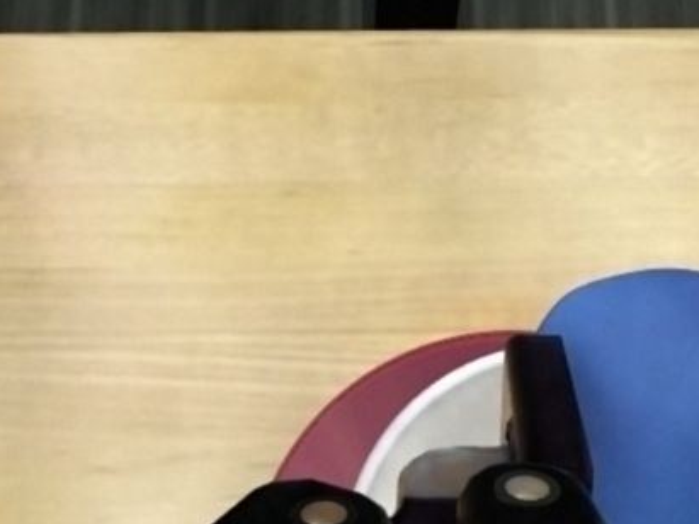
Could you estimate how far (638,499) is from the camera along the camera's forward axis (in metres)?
0.155

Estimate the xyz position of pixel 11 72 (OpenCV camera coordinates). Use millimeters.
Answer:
(-104, -58, 413)

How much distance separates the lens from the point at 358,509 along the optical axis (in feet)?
0.376

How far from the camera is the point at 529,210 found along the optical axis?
1.301 ft

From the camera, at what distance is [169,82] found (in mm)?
412

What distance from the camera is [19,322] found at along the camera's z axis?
383mm

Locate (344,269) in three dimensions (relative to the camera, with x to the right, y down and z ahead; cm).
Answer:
(-0.1, 0.2, 38.9)

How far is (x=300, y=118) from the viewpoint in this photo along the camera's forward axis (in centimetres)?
40.8

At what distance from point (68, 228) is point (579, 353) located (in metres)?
0.258

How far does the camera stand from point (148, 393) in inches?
14.78

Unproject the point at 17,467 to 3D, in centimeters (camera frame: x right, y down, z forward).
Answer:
(-9.1, 5.6, 36.8)

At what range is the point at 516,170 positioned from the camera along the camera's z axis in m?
0.401

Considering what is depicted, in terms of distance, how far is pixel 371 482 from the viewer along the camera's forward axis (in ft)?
0.812
